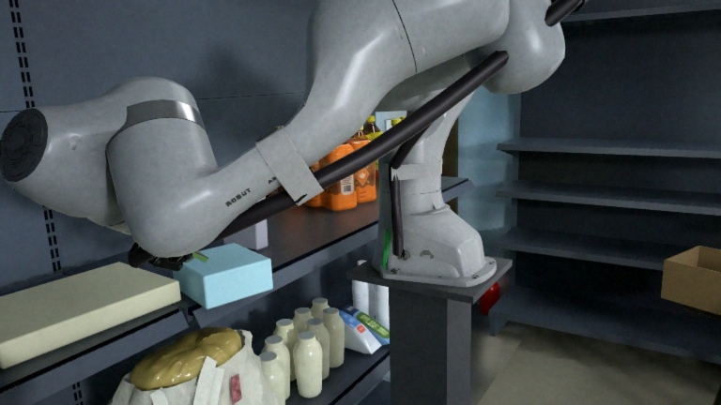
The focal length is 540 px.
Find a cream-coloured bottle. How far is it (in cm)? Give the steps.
Pixel: (311, 381)
Endpoints: (307, 331), (307, 397)
Span in pixels = 397 - 331 = 66 px
True span ≈ 15.2 cm
Depth = focal length * true span / span in pixels = 540 * 15.2 / 66 = 124.4 cm
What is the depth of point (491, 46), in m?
0.56
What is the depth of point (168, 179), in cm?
46.5
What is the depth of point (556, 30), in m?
0.56
